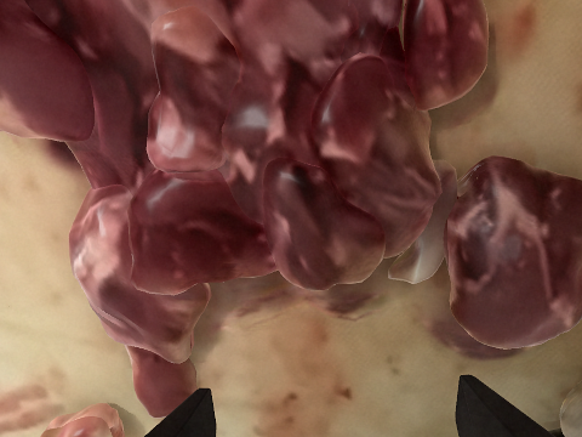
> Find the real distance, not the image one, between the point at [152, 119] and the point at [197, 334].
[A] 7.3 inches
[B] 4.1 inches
B
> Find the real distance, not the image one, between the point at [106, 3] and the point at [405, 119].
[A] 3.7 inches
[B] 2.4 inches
A
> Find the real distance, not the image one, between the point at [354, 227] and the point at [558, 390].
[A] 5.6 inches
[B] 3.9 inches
A
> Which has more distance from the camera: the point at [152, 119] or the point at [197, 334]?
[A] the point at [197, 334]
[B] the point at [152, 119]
A
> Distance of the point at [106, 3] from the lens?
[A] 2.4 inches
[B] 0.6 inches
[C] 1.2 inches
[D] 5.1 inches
D
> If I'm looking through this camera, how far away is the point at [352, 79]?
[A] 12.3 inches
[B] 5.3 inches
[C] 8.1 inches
B
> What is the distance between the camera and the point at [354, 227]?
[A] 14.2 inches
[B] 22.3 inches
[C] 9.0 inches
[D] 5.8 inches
D
